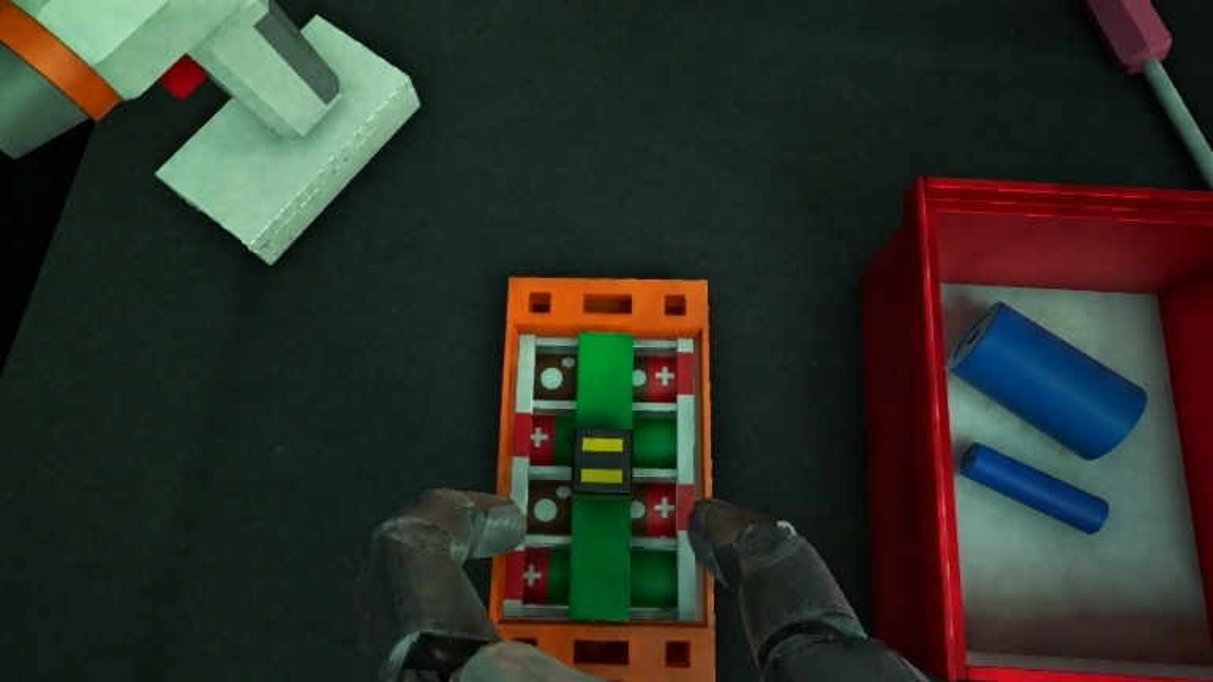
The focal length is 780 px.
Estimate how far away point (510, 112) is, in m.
0.350
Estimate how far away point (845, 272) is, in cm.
32.8
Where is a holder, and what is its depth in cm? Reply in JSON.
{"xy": [607, 422], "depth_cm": 27.4}
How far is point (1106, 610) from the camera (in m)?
0.283
